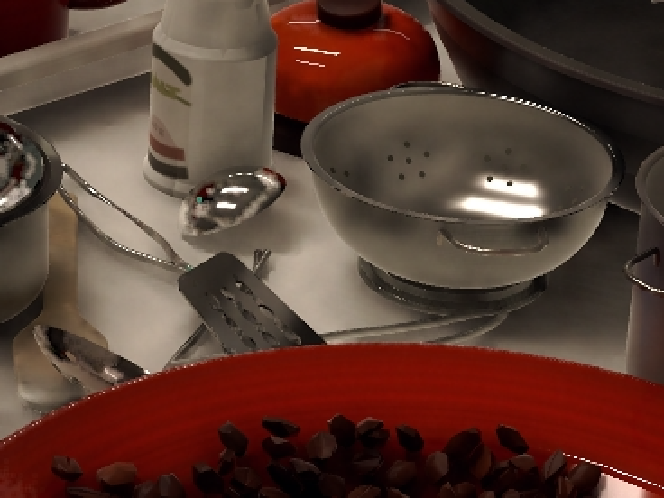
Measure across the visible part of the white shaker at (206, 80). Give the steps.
Actual size ≈ 3.9 cm
Edges: (151, 80), (275, 82)
Size in the image = √((275 - 151)² + (82 - 80)²) = 124 px
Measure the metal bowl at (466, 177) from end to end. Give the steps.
Actual size ≈ 8.6 cm
Edges: (312, 175), (596, 226)
Size in the image = √((596 - 312)² + (226 - 175)²) = 289 px
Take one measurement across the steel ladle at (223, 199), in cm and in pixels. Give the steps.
Actual size ≈ 3.5 cm
Edges: (177, 223), (276, 173)
Size in the image = √((276 - 177)² + (223 - 173)²) = 111 px
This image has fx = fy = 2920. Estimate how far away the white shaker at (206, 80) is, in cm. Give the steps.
Distance from the camera = focal length · actual size / size in the image = 2920 · 3.9 / 124 = 91.8 cm
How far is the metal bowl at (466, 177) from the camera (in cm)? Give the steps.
Distance from the camera = focal length · actual size / size in the image = 2920 · 8.6 / 289 = 86.9 cm
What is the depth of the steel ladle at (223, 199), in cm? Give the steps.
Distance from the camera = focal length · actual size / size in the image = 2920 · 3.5 / 111 = 92.1 cm
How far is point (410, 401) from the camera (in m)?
0.784
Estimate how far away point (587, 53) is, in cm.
105.8
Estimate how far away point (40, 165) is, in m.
0.848
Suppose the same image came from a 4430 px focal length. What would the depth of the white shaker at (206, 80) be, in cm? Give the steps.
Distance from the camera = focal length · actual size / size in the image = 4430 · 3.9 / 124 = 139.3 cm
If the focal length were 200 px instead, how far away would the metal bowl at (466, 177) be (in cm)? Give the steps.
Distance from the camera = focal length · actual size / size in the image = 200 · 8.6 / 289 = 6.0 cm
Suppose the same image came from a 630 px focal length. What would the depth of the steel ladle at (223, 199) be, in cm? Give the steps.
Distance from the camera = focal length · actual size / size in the image = 630 · 3.5 / 111 = 19.9 cm
